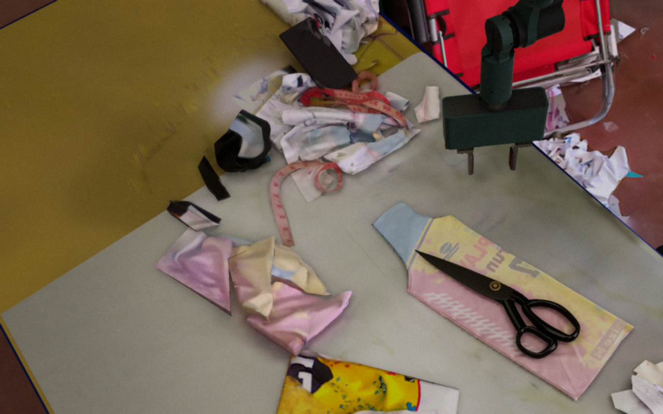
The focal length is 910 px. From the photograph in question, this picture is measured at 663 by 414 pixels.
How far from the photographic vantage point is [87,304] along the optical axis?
4.857ft

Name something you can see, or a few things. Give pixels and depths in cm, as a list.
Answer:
- crumpled white scraps [298,86]: 166.6 cm
- pale pinkish offcut [430,110]: 163.2 cm

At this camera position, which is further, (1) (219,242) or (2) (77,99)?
(2) (77,99)

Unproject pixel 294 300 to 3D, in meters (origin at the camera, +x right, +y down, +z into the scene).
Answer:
(-0.057, 0.146, 1.417)

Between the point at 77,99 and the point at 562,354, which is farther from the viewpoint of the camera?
the point at 77,99

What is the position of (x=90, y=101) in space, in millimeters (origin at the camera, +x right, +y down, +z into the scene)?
(-464, -203, 1755)

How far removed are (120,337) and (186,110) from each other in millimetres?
480

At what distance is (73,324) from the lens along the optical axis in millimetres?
1461

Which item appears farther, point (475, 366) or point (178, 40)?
point (178, 40)

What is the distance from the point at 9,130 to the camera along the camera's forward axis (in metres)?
1.733

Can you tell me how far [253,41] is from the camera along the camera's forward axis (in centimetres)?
180.4

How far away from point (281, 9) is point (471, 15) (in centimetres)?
75.9

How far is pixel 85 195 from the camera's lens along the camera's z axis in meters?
1.617

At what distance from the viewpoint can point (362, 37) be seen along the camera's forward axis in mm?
1756

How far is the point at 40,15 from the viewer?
75.68 inches

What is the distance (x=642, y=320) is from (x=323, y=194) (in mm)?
550

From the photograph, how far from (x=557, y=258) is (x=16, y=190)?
95.2 cm

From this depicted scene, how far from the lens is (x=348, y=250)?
1.488 meters
